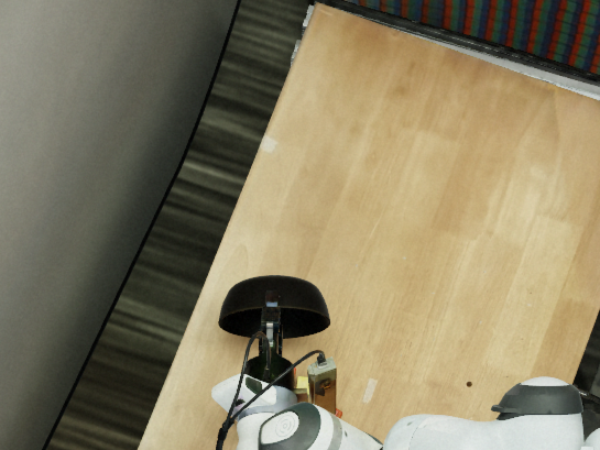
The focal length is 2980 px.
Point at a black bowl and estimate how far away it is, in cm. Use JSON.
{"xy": [303, 310], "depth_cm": 463.5}
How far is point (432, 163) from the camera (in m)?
4.802
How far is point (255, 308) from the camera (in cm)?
449.1
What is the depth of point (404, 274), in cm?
474.7
